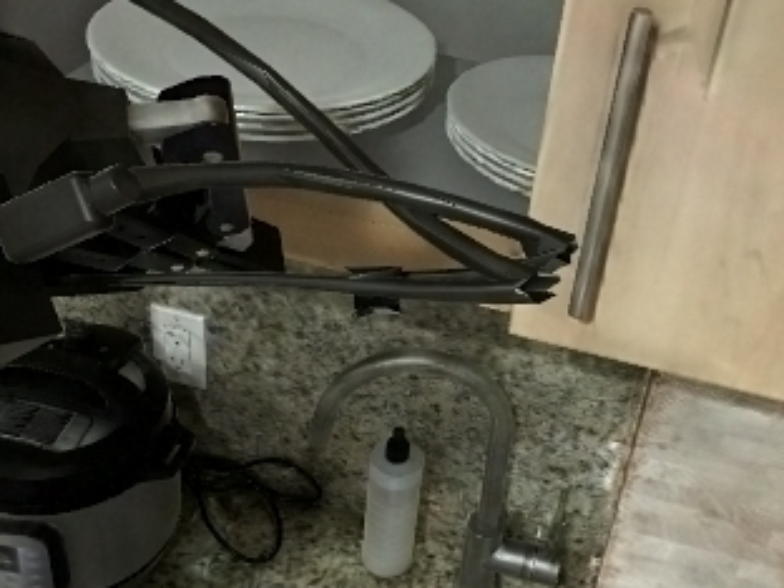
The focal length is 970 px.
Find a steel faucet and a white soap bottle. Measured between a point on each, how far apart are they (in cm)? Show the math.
Steel faucet: at (483, 561), depth ≈ 113.3 cm
White soap bottle: at (385, 559), depth ≈ 115.6 cm
Offset across the image ≈ 11.7 cm
Depth offset = 115.6 - 113.3 = 2.3 cm
Straight-line distance = sqrt(offset across the image^2 + depth offset^2) = sqrt(11.7^2 + 2.3^2) = 11.9 cm
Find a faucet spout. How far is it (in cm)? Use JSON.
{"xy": [317, 430], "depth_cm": 102.7}
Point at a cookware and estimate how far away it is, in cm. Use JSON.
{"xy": [81, 403], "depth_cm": 102.2}
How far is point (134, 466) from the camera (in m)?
1.024
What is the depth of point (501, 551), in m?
1.134
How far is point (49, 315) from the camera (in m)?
0.191
